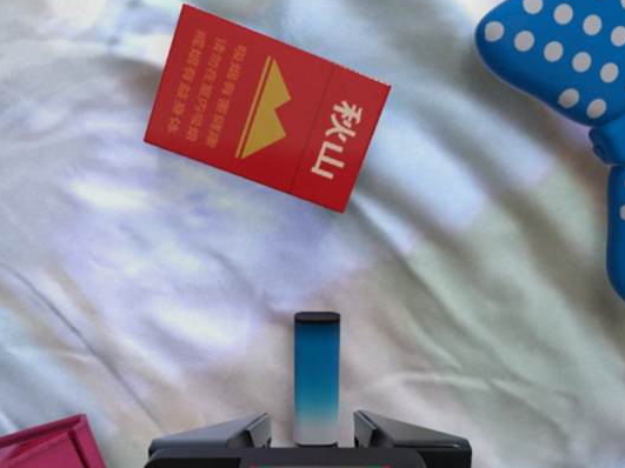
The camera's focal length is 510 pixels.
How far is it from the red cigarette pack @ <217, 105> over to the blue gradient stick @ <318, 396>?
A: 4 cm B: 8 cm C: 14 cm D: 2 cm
C
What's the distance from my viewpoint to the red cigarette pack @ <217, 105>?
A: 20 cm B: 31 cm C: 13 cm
A
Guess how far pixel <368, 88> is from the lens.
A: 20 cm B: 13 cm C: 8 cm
A
